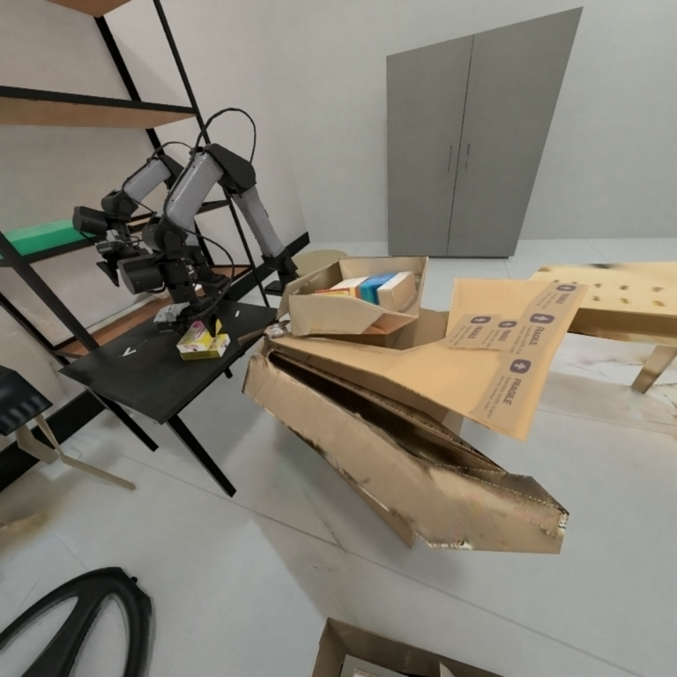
- distance the shelf rack at <75, 107> to the brown cardboard box at <403, 461> (cm): 135
- nearest pick (the point at <491, 50>, the beige chair at <42, 451>): beige chair at <42, 451>
- viewer distance to the shelf rack at <75, 107> (cm): 82
- depth at the open cardboard box at <367, 320> (cm): 50
- the point at <407, 337> camera distance (cm): 66
- the point at <407, 337> → the beige chair at <42, 451> length (cm): 138
- farther item, the point at <435, 461> vs the point at <195, 221>: point at <195, 221>
- d(the point at <230, 174>, the open cardboard box at <367, 320>) (cm): 50
